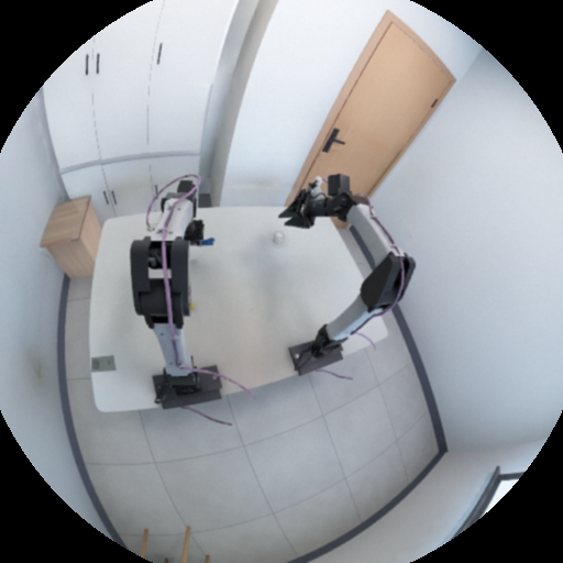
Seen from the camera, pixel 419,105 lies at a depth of 102.3 cm.
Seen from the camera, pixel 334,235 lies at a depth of 111.1 cm.
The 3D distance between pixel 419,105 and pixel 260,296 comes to 189.4 cm.
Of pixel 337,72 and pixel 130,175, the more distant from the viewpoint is pixel 130,175.
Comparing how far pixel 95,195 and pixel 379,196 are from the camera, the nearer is pixel 95,195.
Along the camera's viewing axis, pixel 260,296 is 79.0 cm out.
